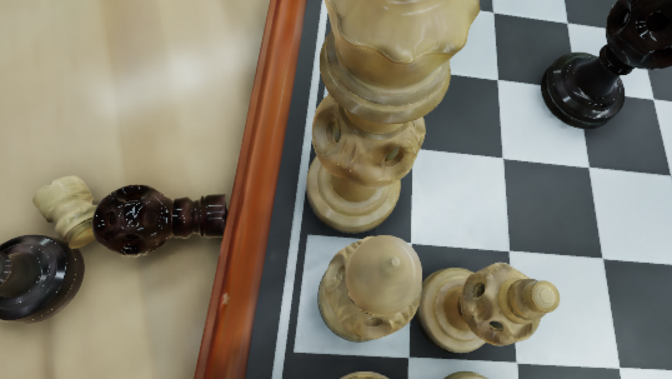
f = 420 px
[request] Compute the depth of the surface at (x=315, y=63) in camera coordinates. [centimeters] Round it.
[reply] 18 cm
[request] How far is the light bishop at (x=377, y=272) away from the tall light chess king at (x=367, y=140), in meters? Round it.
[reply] 0.04 m
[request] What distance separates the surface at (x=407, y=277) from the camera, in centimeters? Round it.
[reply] 8 cm
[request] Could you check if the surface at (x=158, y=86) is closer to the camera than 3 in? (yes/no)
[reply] No
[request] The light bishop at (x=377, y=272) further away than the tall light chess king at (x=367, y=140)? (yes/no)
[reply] No
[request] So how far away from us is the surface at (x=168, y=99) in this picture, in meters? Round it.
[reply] 0.20 m
